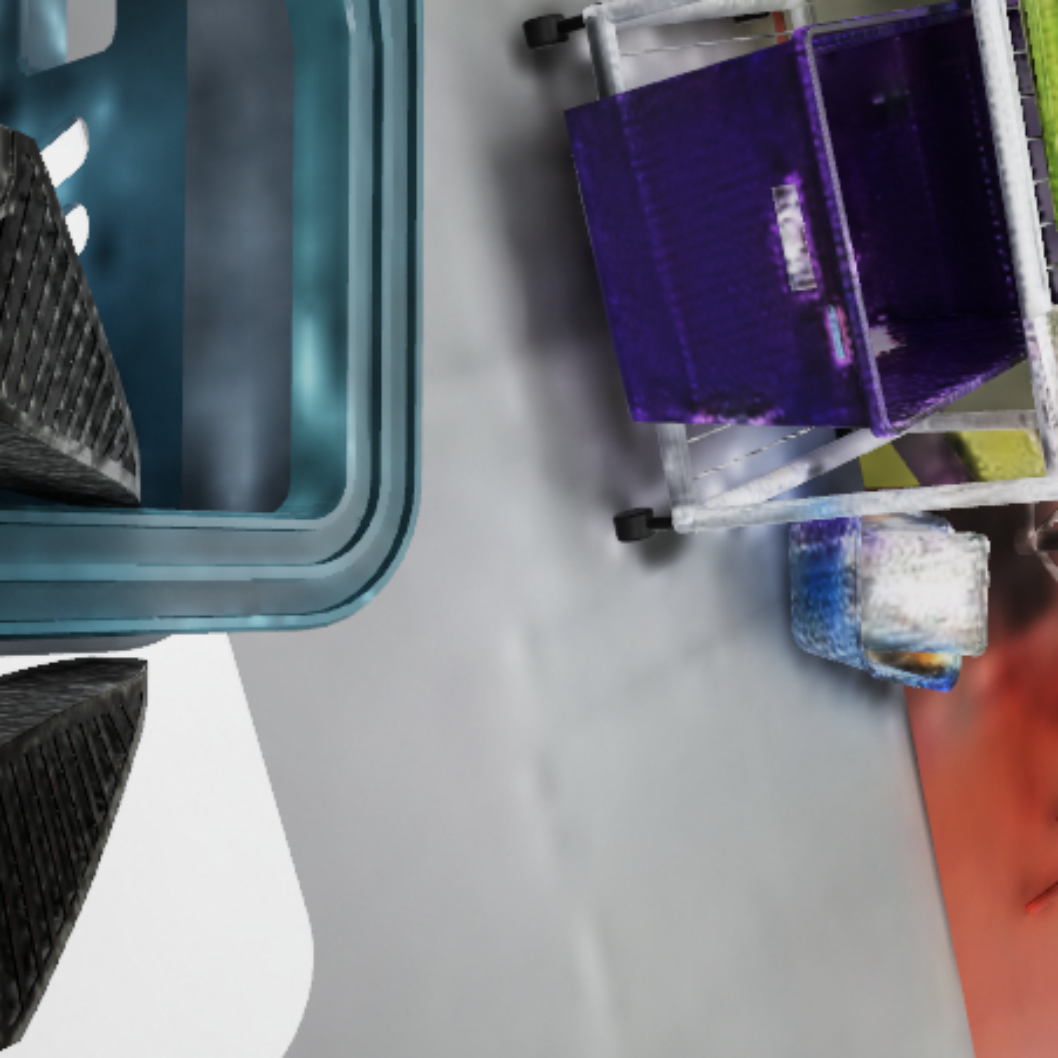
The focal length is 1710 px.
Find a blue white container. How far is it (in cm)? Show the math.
Pixel: (914, 581)
Edges: (791, 600), (987, 600)
Size in pixels = 987 - 791 = 196 px
Physical size ≈ 23.0 cm
Distance from the camera = focal length · physical size / size in pixels = 1710 · 23.0 / 196 = 200.7 cm
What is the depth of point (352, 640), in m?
1.506
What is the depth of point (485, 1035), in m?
1.612
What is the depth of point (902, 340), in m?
1.825
